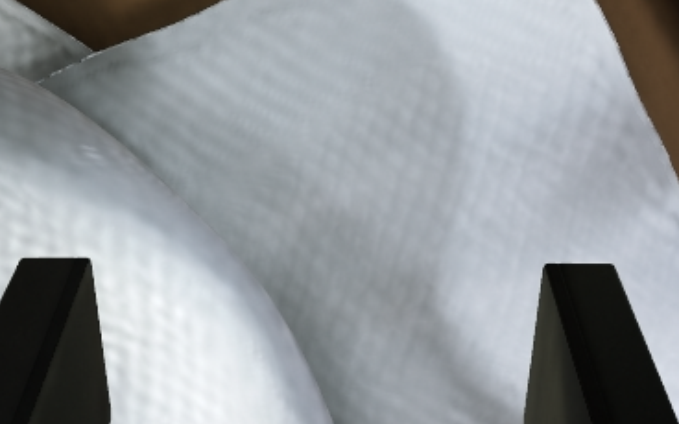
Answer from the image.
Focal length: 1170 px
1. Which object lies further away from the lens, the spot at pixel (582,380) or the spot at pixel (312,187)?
the spot at pixel (312,187)
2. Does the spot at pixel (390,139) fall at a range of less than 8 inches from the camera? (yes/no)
no
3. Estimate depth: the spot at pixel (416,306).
12.2 inches
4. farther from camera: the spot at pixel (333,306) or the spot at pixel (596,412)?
the spot at pixel (333,306)
